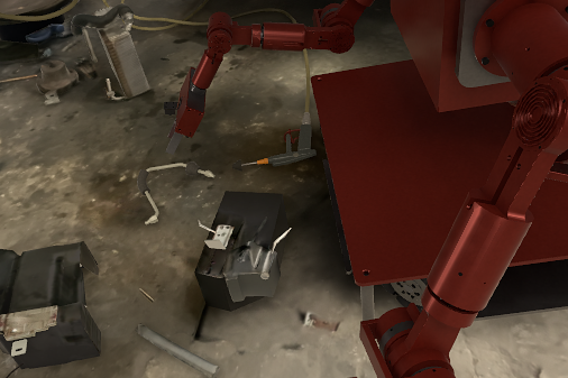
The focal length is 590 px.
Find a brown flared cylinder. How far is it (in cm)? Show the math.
Location: (53, 81)
Edge pixels: (38, 76), (78, 76)
Size in the image = 78 − 38 = 40 px
True size ≈ 13.7 cm
Distance from the camera = focal length × true size / size in the image = 590 × 13.7 / 40 = 202.1 cm
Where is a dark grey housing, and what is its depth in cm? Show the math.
Location: (46, 314)
Edge pixels: (35, 249), (46, 366)
Size in the image = √((46 − 35)² + (366 − 249)²) = 118 px
True size ≈ 24.7 cm
Distance from the camera = focal length × true size / size in the image = 590 × 24.7 / 118 = 123.5 cm
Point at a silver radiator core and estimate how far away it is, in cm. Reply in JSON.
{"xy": [111, 18], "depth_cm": 171.8}
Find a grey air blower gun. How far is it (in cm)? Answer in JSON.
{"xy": [304, 153], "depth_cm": 149.4}
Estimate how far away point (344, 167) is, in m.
1.075
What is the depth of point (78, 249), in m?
1.258
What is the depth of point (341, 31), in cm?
128.3
